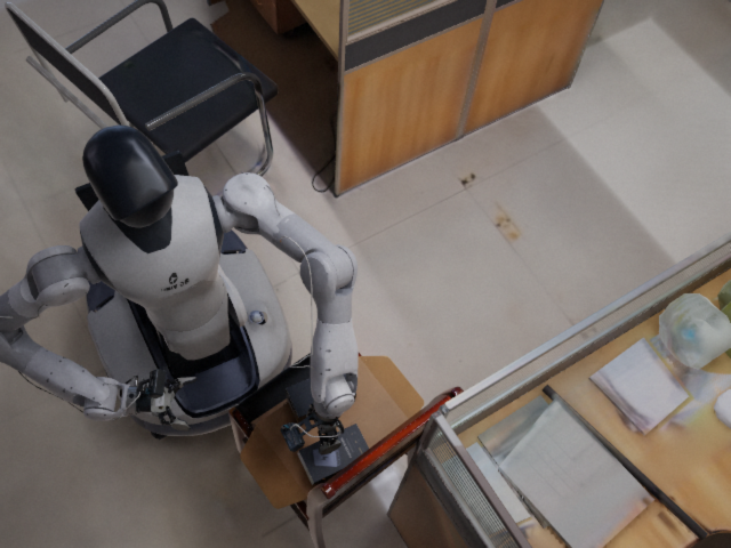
Input: Tell me which of the gray folder near (499, 442) and the point at (314, 9) is more distant from the lens.
Output: point at (314, 9)
Input: I'd like the distance from the camera to the point at (399, 440). In centimetres, please. Just the number.
Output: 200
Input: Tell me the distance between the camera and the black rod near (661, 499). In centimetres, please. Just the number.
Output: 208
Input: What's the depth to the point at (570, 432) (centimetres)? Just the number.
Output: 214
Input: Taking depth into account, what's the distance between the point at (178, 192) and the black rod near (661, 499) (centimetres)? Just the number.
Output: 142
Input: Is it the point at (677, 348) or the point at (336, 314) that's closer to the camera?
Output: point at (336, 314)
